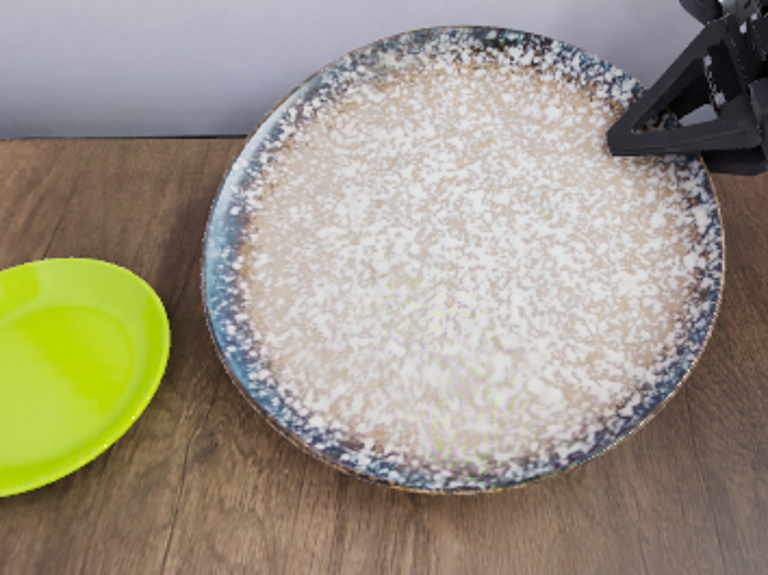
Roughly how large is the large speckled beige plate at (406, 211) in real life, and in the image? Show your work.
Actual size ≈ 27.2 cm
Opposite edges: (202, 261), (724, 261)
Apparent size = 724 - 202 = 522 px
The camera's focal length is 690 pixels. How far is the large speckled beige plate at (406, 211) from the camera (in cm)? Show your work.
Depth = focal length * actual size / apparent size = 690 * 27.2 / 522 = 36.0 cm
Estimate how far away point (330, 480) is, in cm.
36.4
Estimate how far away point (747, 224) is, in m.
0.465
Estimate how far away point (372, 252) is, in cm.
37.8
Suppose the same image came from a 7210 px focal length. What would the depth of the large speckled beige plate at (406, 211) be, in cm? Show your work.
Depth = focal length * actual size / apparent size = 7210 * 27.2 / 522 = 375.7 cm
